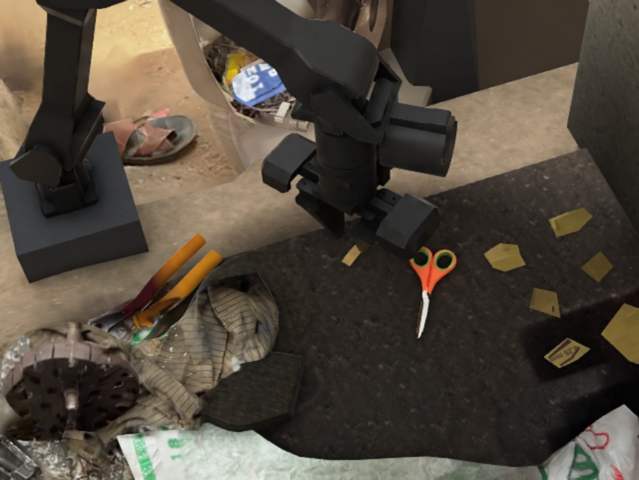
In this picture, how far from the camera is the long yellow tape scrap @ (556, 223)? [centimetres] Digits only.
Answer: 127.8
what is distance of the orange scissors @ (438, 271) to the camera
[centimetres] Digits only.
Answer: 124.3
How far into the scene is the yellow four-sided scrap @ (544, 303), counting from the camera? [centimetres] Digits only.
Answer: 122.0
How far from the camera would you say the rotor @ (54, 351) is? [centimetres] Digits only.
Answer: 112.9
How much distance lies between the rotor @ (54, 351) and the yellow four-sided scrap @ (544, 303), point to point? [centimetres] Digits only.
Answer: 49.8
